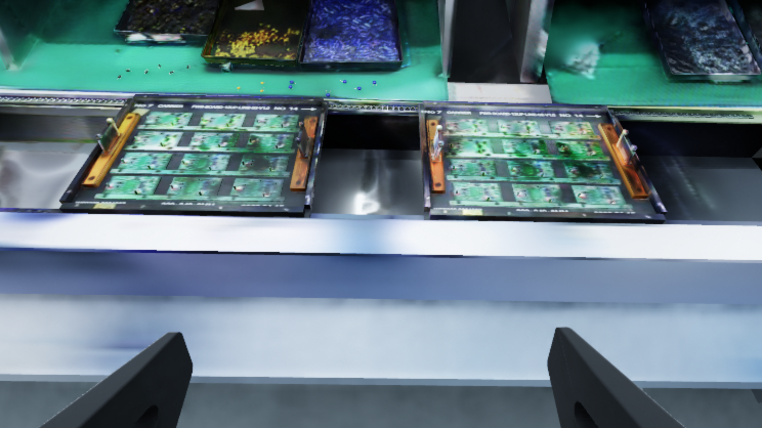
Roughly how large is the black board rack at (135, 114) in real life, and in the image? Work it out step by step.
True span ≈ 32.8 cm
Edges: (91, 153), (320, 157)
Span in pixels = √((320 − 91)² + (157 − 153)²) = 229 px
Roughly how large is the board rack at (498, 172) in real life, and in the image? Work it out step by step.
True span ≈ 32.5 cm
Edges: (420, 160), (642, 164)
Span in pixels = √((642 − 420)² + (164 − 160)²) = 222 px
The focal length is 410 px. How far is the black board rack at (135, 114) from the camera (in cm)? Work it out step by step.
Depth = focal length × true span ÷ span in pixels = 410 × 32.8 ÷ 229 = 58.7 cm
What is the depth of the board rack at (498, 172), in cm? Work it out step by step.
Depth = focal length × true span ÷ span in pixels = 410 × 32.5 ÷ 222 = 60.0 cm
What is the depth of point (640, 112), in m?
0.710
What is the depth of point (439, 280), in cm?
54.2
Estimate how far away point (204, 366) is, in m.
0.567
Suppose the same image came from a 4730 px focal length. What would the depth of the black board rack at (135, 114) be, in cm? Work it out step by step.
Depth = focal length × true span ÷ span in pixels = 4730 × 32.8 ÷ 229 = 677.5 cm
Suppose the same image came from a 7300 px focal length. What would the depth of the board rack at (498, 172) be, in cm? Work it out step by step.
Depth = focal length × true span ÷ span in pixels = 7300 × 32.5 ÷ 222 = 1068.7 cm
